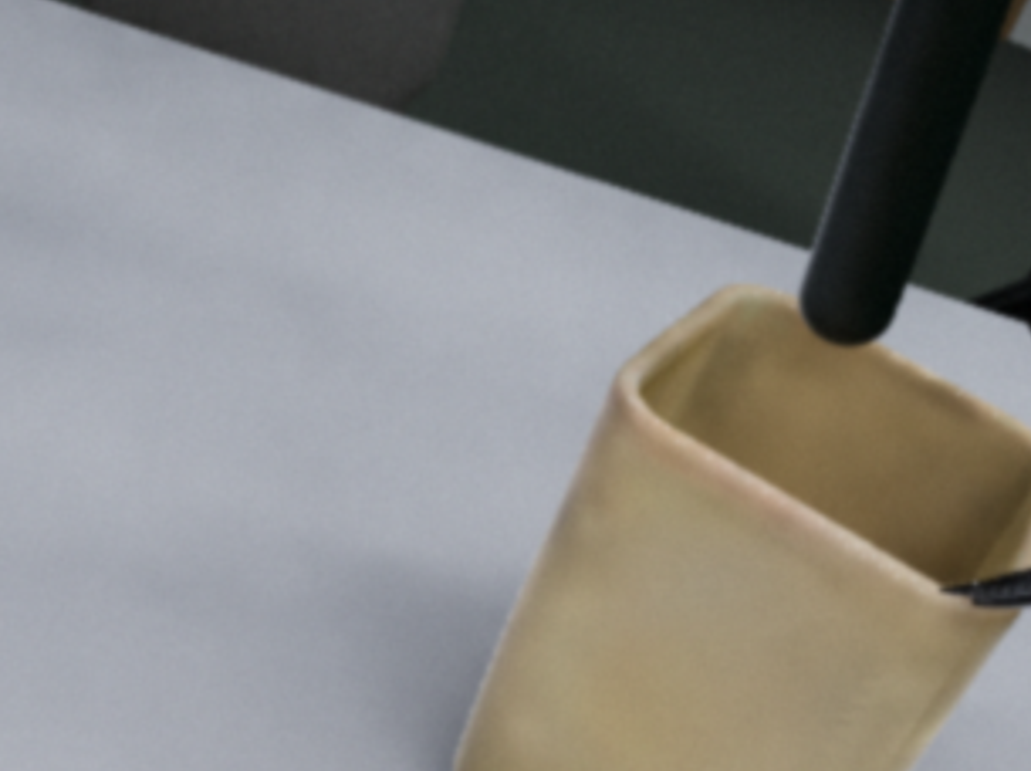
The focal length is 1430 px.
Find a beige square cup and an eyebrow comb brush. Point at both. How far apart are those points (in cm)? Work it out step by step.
Beige square cup: pixel (775, 498), depth ≈ 23.6 cm
Eyebrow comb brush: pixel (998, 590), depth ≈ 21.9 cm
Offset in the image plane ≈ 3.5 cm
Depth offset = 23.6 − 21.9 = 1.7 cm
Distance = √(offset in the image plane² + depth offset²) = √(3.5² + 1.7²) = 3.9 cm
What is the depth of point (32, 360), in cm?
37.2
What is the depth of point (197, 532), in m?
0.341
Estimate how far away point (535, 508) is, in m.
0.398
